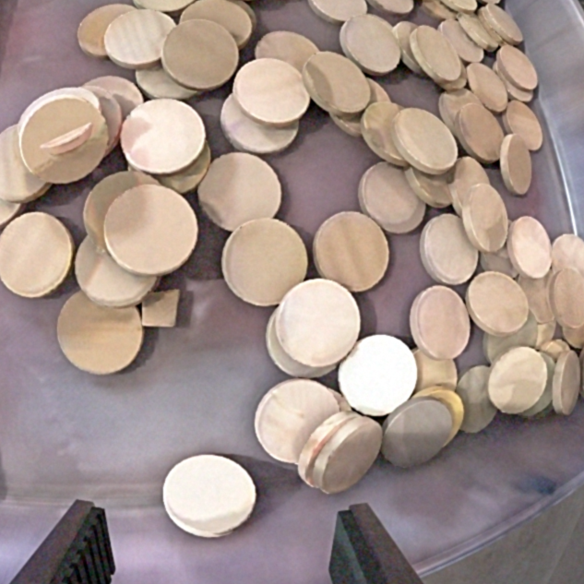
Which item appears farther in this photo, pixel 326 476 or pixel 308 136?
pixel 308 136

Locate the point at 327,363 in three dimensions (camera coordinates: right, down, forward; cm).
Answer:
(1.4, 2.8, 15.6)

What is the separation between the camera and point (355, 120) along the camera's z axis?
0.17 meters

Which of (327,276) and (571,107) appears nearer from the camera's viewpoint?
(327,276)

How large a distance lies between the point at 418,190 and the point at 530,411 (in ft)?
0.43

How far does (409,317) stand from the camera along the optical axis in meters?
0.18

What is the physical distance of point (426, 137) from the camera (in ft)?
0.55

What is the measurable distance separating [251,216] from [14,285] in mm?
101

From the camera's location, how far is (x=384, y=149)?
0.538ft

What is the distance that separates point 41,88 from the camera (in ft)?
0.45

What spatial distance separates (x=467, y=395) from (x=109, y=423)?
0.16 m

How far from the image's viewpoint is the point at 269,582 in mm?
103

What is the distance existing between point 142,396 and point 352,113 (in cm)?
15.2

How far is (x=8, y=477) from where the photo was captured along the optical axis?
4.98 inches

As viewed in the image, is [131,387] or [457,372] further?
[457,372]

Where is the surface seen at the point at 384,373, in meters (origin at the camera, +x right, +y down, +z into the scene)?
(0.040, 0.035, 0.165)

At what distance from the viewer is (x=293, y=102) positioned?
16.0 centimetres
